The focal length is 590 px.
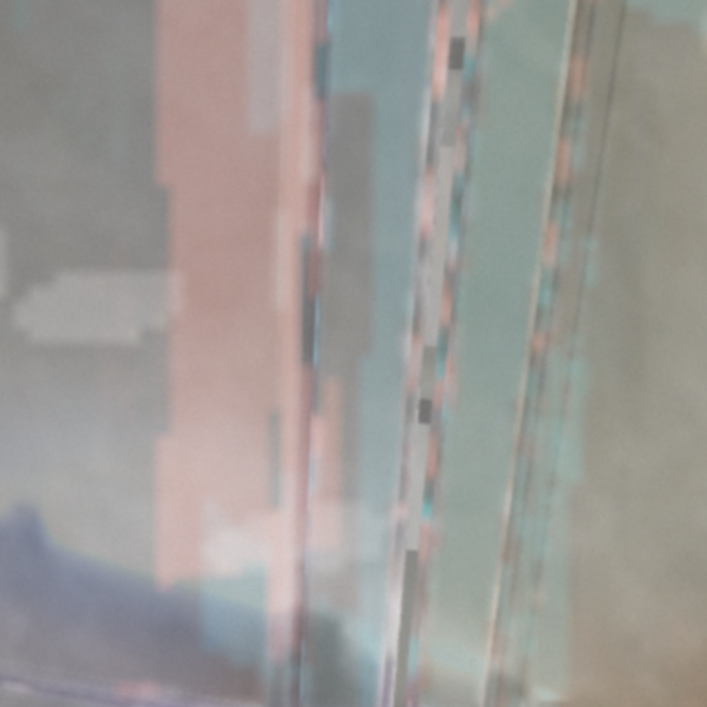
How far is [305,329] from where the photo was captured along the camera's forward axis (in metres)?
0.368

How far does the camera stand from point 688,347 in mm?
327

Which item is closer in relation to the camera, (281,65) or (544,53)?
(544,53)

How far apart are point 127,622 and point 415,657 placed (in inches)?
8.31

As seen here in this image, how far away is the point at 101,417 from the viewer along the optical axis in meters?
0.400

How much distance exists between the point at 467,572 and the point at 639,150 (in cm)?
26.7

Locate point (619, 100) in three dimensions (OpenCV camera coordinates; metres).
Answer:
(0.139, -0.131, 0.318)

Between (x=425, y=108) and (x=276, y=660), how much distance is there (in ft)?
1.219

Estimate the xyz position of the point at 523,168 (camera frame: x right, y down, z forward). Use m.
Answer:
(0.094, -0.100, 0.332)

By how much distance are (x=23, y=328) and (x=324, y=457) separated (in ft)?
0.715

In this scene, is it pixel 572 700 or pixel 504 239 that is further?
pixel 572 700

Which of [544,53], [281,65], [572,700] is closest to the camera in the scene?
[544,53]

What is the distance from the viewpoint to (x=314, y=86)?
0.346 m

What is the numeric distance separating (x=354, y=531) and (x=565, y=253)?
0.214 meters

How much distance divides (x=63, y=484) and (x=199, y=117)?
0.262 metres

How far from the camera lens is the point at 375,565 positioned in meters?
0.378

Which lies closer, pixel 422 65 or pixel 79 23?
pixel 422 65

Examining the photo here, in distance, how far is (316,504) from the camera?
0.380 metres

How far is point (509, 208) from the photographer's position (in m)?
0.336

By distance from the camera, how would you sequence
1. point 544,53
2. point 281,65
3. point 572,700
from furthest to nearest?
point 572,700, point 281,65, point 544,53

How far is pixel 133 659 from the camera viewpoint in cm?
42.7

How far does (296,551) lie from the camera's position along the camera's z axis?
0.392 meters

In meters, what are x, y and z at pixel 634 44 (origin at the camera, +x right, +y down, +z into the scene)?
(0.144, -0.156, 0.313)
